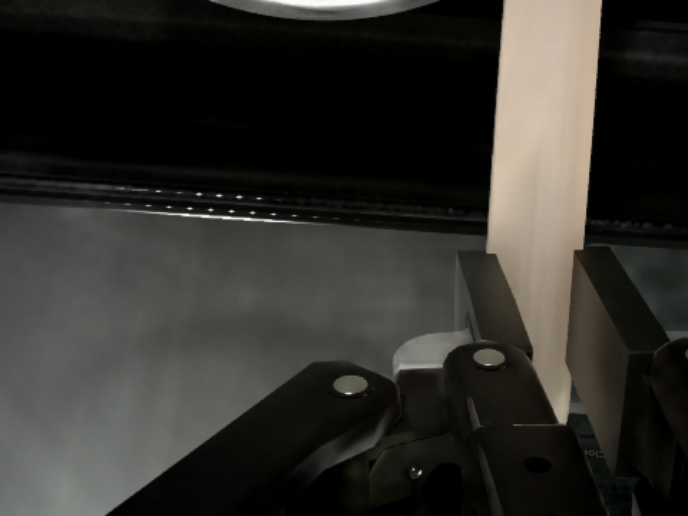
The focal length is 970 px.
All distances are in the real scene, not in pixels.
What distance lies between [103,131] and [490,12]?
0.522 ft

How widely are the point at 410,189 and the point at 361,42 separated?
6.1 centimetres

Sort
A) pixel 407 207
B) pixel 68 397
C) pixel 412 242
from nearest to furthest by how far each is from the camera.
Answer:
pixel 68 397, pixel 412 242, pixel 407 207

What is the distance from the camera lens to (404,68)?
1.353 ft

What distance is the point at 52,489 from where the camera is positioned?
0.943ft

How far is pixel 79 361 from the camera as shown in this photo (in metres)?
0.31

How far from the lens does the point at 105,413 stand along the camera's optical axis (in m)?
0.30

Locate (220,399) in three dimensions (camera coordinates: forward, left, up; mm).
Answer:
(302, 38, -44)

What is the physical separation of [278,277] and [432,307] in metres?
0.05

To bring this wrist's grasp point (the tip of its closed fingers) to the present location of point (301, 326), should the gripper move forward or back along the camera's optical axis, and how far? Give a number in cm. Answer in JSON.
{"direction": "forward", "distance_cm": 14.4}

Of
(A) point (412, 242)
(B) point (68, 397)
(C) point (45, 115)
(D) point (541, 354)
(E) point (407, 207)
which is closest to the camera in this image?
(D) point (541, 354)

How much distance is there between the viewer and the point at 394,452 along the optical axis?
0.12 metres

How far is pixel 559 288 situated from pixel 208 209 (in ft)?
0.62

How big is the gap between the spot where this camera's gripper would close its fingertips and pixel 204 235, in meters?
0.18

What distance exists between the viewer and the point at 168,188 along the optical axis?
1.191ft

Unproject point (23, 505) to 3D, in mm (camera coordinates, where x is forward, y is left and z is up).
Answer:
(285, 93, -72)

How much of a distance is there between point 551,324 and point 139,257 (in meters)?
0.19

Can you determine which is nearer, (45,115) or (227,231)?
(227,231)

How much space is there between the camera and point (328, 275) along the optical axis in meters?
0.33

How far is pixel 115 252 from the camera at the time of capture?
32.7 centimetres

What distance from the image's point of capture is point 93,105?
1.292ft

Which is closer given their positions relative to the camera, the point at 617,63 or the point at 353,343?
the point at 353,343

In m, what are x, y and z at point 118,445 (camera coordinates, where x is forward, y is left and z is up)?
(0.294, 0.068, -0.056)

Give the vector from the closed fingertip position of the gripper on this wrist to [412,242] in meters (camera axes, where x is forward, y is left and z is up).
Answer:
(0.160, 0.010, 0.013)

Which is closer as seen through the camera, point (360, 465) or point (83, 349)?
point (360, 465)

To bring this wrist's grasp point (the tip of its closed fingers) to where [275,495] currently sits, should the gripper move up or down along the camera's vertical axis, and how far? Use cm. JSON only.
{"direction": "down", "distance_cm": 1.7}

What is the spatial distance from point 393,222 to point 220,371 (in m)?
0.08
